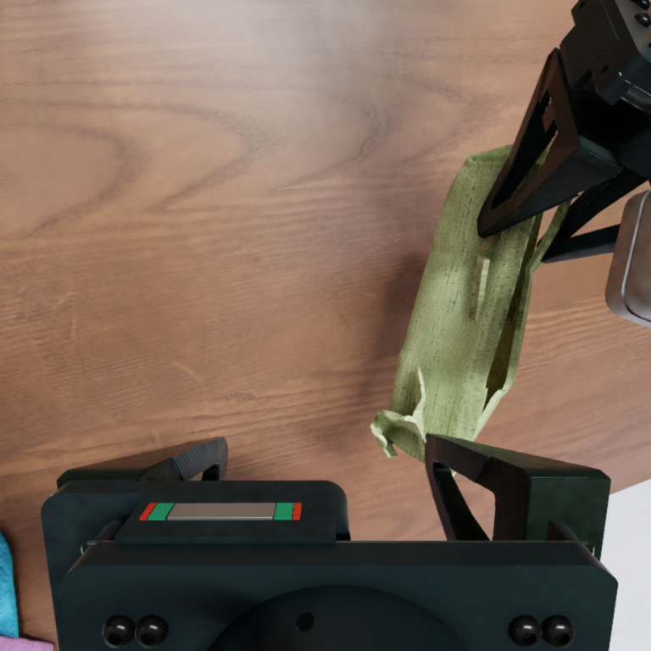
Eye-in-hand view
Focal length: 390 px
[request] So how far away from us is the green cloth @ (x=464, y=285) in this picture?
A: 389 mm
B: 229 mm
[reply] B: 229 mm
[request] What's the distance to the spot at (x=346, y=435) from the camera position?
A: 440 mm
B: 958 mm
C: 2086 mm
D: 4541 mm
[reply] A: 440 mm
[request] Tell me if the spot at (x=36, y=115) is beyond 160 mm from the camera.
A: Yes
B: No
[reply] A: Yes
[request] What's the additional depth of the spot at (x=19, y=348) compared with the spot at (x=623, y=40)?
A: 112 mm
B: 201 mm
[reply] B: 201 mm
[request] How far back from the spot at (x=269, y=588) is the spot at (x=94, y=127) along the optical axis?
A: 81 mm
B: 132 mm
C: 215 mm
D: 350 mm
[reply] C: 215 mm
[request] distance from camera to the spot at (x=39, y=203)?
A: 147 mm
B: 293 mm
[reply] B: 293 mm
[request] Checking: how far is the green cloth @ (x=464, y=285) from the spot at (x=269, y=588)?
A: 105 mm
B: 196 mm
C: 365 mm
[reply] B: 196 mm
